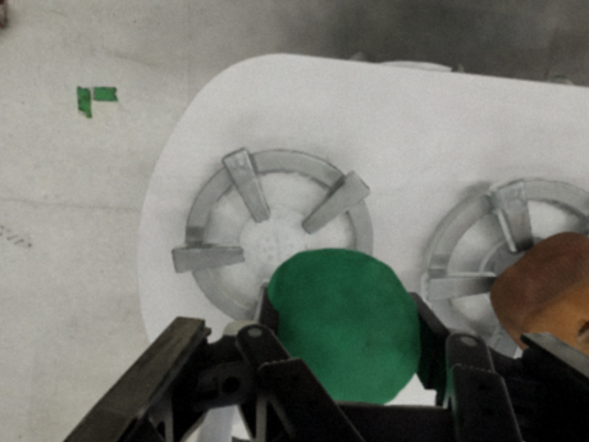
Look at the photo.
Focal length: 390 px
The distance from the camera to the spot at pixel (466,408) comes out to 87 mm.
Seen from the camera, the spot at pixel (567,310) lies at a depth of 210 mm.
The distance from the camera to the spot at pixel (448,400) is 101 mm.
Between the spot at pixel (118,427) and the spot at pixel (147,246), the lens is nearest to the spot at pixel (118,427).
The spot at pixel (200,326) is at a depth of 112 mm.
The depth at the spot at pixel (341,136) is 262 mm.
